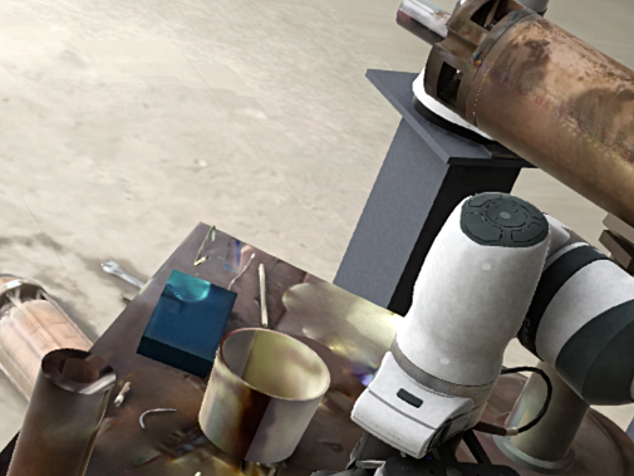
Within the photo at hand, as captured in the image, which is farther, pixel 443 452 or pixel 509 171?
pixel 509 171

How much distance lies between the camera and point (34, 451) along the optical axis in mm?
1238

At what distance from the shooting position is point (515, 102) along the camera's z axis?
5.318 ft

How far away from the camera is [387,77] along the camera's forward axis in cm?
241.0

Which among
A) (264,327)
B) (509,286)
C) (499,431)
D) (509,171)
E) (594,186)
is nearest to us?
(509,286)

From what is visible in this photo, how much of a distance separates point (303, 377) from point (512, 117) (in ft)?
1.055

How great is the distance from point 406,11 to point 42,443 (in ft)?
2.253

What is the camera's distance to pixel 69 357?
124.3 centimetres

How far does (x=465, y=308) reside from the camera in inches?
49.59

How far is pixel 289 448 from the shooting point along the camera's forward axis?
5.210 ft

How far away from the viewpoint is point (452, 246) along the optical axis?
125.8 centimetres

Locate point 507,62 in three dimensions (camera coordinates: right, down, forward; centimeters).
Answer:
(18.4, -17.0, 162.5)

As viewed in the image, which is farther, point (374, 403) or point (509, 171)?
point (509, 171)

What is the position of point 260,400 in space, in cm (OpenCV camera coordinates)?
(-5.1, 14.6, 153.5)

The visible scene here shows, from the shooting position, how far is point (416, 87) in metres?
2.337

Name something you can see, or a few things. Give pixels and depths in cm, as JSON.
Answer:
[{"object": "blue box", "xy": [173, 337], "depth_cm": 166.4}, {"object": "round open container", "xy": [266, 364], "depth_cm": 163.8}]

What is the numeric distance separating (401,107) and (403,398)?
1.103m

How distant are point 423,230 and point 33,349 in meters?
0.670
